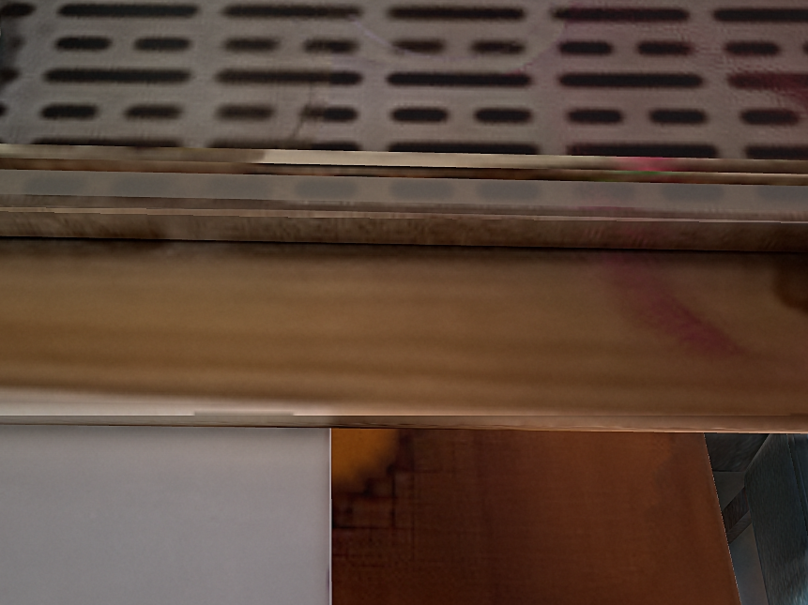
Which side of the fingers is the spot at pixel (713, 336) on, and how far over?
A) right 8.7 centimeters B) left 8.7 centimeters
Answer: A)
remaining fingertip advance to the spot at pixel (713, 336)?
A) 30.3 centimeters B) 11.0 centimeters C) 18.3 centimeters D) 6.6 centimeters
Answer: B)
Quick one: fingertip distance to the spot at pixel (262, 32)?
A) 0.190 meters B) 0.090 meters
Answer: A)
